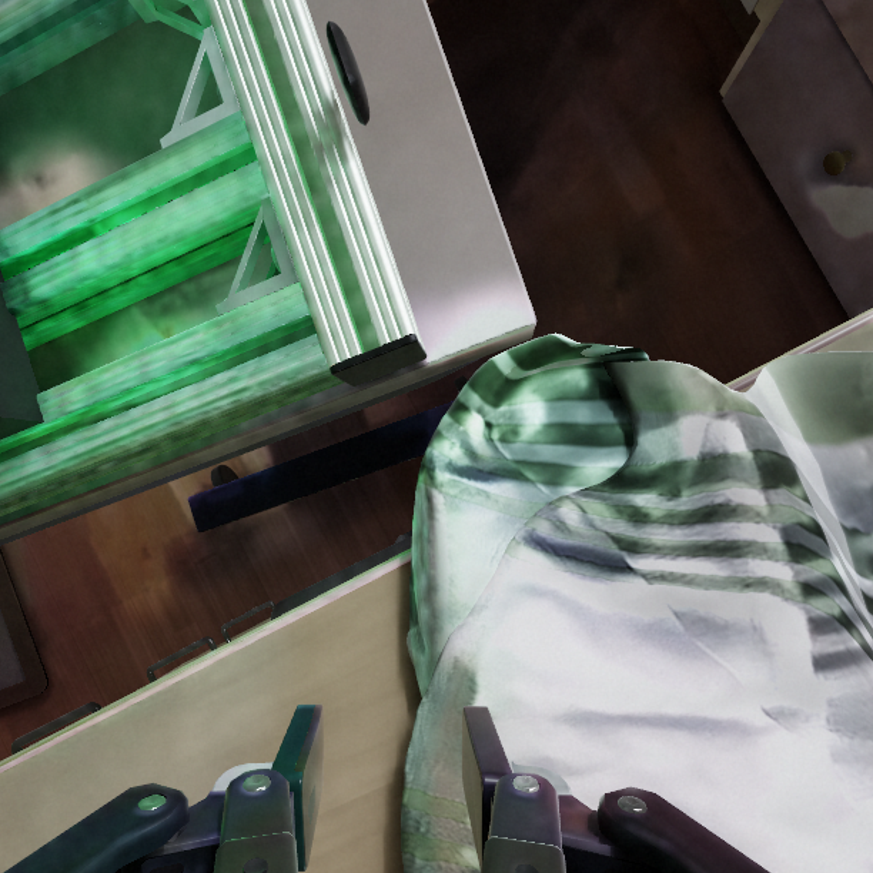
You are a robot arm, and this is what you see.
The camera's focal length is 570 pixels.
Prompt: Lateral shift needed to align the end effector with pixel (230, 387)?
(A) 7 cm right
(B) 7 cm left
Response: (B) 7 cm left

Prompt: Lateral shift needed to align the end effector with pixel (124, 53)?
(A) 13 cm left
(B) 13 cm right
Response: (A) 13 cm left

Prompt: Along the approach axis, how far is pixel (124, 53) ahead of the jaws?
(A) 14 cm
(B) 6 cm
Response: (A) 14 cm

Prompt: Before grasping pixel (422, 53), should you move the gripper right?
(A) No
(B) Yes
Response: (B) Yes

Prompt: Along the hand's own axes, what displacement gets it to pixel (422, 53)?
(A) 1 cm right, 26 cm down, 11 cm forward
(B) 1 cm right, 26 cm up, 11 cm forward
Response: (B) 1 cm right, 26 cm up, 11 cm forward

